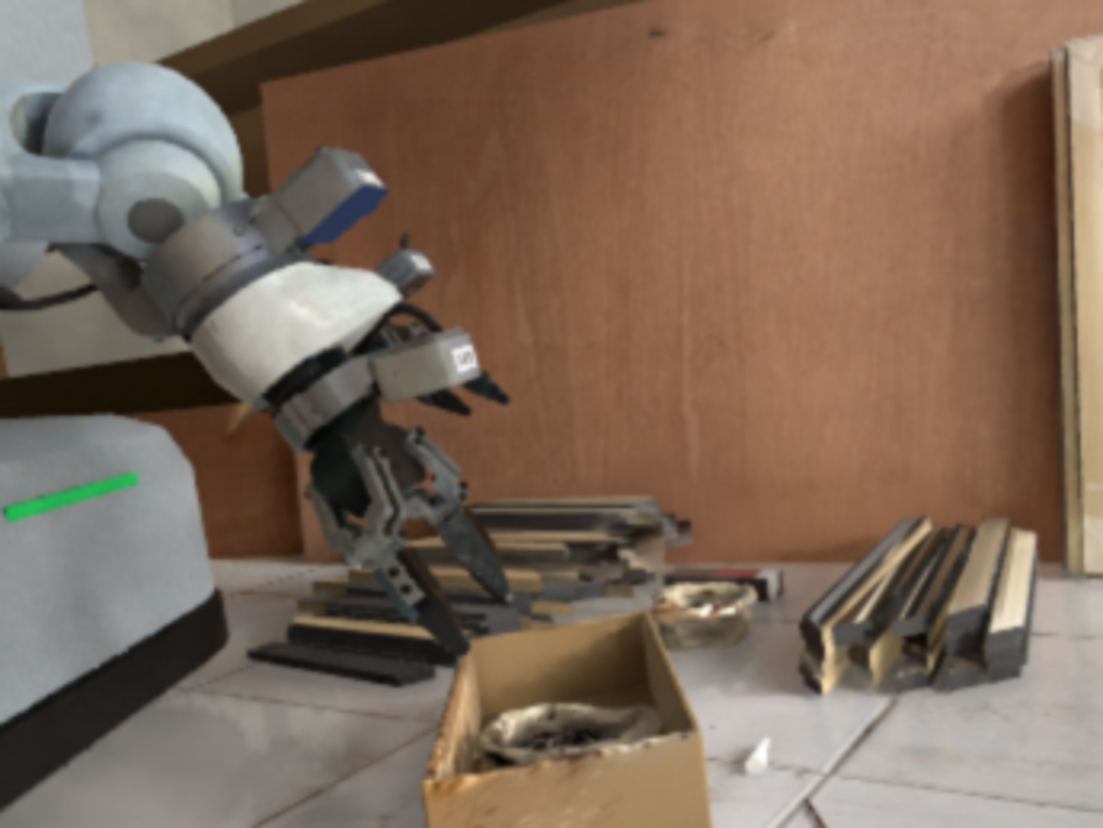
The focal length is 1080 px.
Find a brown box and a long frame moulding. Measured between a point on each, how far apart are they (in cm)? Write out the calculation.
Brown box: at (647, 804), depth ≈ 55.1 cm
Long frame moulding: at (1015, 596), depth ≈ 79.8 cm
Difference in the image plane ≈ 29.9 cm
Depth difference = 79.8 - 55.1 = 24.7 cm
Straight-line distance = sqrt(difference in the image plane^2 + depth difference^2) = sqrt(29.9^2 + 24.7^2) = 38.8 cm
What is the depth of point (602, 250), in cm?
125.5
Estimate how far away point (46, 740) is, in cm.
66.0
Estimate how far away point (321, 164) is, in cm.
52.0
